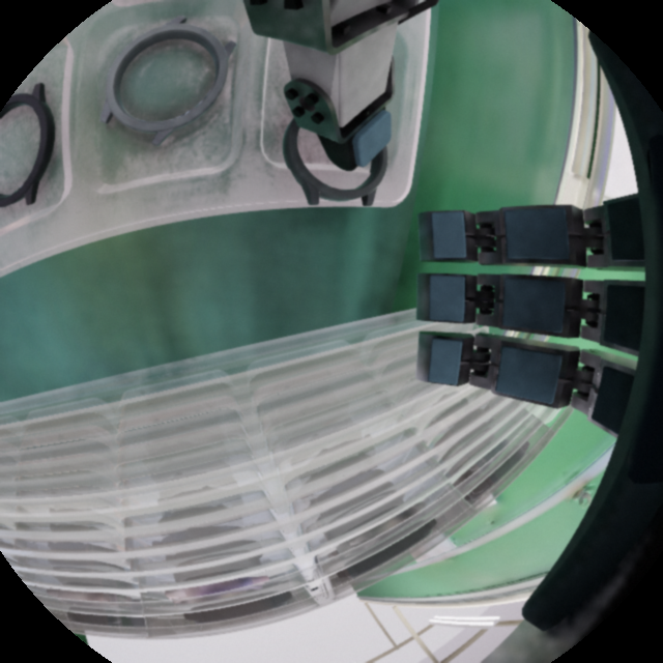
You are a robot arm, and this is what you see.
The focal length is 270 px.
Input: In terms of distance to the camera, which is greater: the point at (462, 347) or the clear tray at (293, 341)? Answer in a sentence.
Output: The clear tray at (293, 341) is further.
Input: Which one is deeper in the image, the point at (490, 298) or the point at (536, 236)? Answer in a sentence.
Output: The more distant is the point at (490, 298).
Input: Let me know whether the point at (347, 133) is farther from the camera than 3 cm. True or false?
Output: true
